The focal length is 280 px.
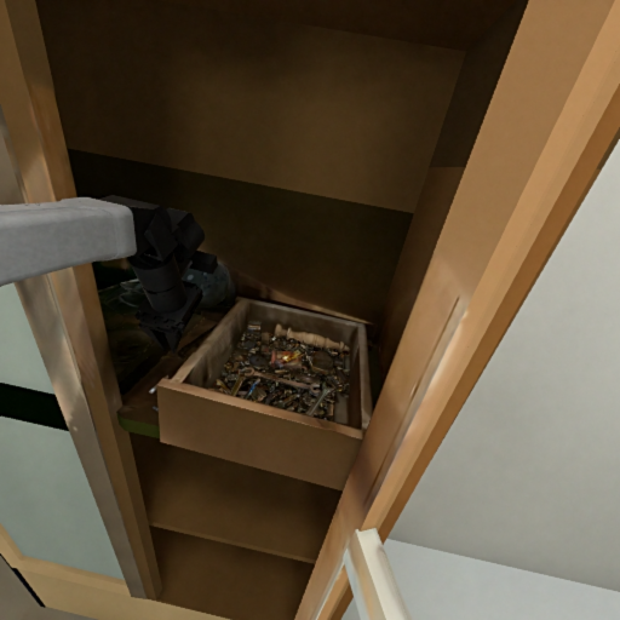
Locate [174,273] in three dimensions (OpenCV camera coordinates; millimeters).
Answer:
(-200, -55, 412)

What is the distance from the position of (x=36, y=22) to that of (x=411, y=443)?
54.0cm

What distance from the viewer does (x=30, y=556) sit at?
82.2cm

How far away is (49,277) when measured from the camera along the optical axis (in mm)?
353

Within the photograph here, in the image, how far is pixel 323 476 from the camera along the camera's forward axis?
1.377 ft

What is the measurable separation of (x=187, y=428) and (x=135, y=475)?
0.298 meters

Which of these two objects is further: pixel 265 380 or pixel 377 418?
pixel 265 380

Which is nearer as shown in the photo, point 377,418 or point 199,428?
point 377,418

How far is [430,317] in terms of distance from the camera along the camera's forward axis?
24.7 cm

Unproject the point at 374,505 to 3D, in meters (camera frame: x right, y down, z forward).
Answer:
(0.078, 0.237, 0.336)

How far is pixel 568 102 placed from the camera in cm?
15.2

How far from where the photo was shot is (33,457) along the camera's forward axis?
1.862 ft

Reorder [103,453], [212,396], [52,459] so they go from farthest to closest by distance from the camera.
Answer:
[52,459] → [103,453] → [212,396]

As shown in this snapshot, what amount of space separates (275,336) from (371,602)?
1.491 ft

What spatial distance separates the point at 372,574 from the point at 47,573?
111.4 cm

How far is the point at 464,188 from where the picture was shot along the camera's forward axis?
0.215 m

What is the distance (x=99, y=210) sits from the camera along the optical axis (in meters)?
0.279
